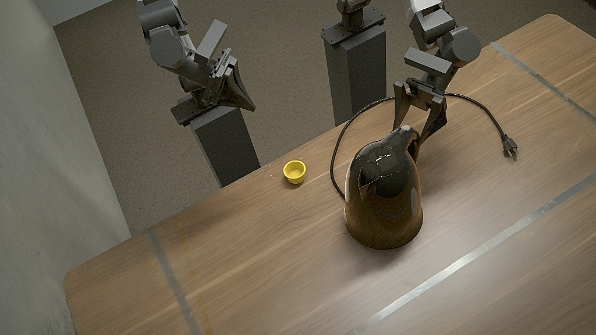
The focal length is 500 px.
- How wide is the black kettle @ x=390, y=180, so I know how far to open the claw, in inches? Leave out the unit.
= 5.8
- the kettle power cable @ x=510, y=145 or the black kettle @ x=390, y=180 nearer to camera
= black kettle
- If you stretched a string from the kettle power cable @ x=510, y=145 straight to the yellow cup @ x=298, y=167, how long would it be, in inches? Leave out the unit.
= 19.5
